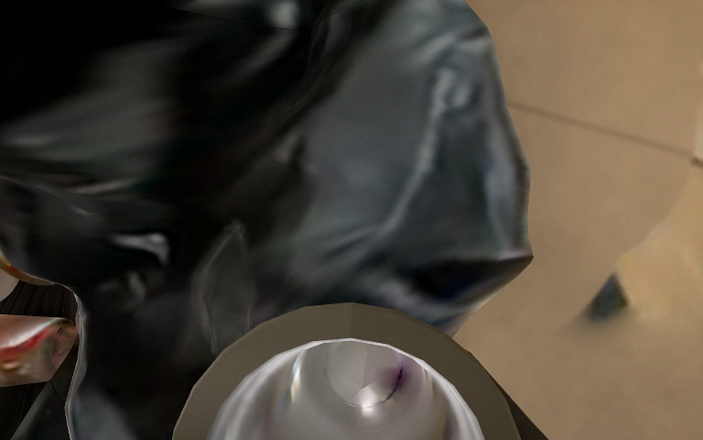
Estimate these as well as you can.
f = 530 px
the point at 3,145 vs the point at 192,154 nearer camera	the point at 3,145
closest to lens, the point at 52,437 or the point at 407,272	the point at 407,272
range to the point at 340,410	11.0 cm
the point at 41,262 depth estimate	16.1 cm
